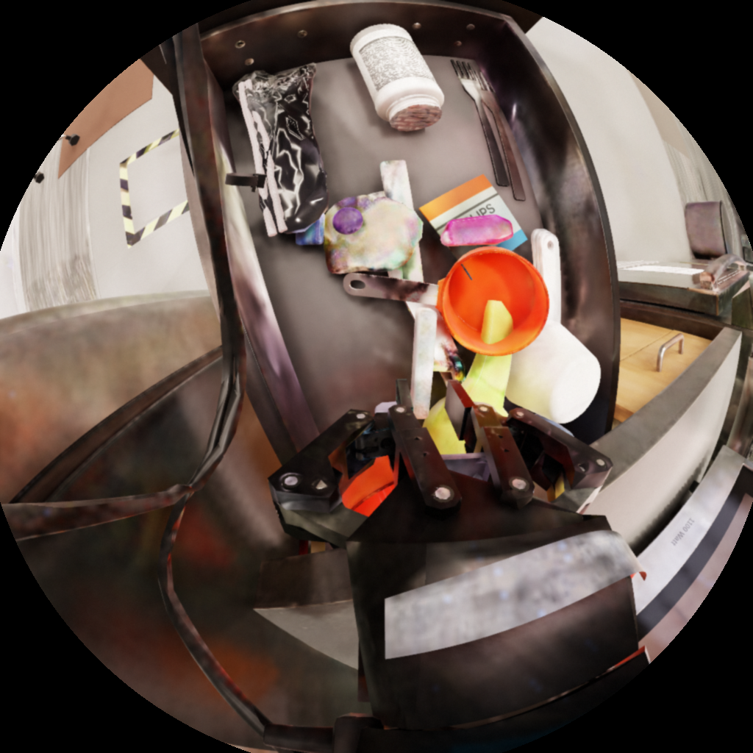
In this picture, the white bottle at (390, 78) is left of the gripper or right? Tell me briefly.
Hmm, left.
What move do the gripper fingers need, in their own frame, to reach the fork at (492, 104)? Tell me briefly.
Looks like 3.1 in to the right, 10.1 in up and 3.3 in forward.
If the hand keeps moving straight where it points, how far until the fingertips are level with the red measuring cup at (527, 311)? Tell me briefly.
1.4 in.
Does the direction the gripper faces take it within 2 in of the flat rounded slab at (357, 237)?
No.
The red measuring cup at (527, 311) — left of the gripper or not?
No.
The red measuring cup at (527, 311): how far above or below the gripper axis, as the wrist camera sees it? Tell me briefly.
Move 2.0 in up.
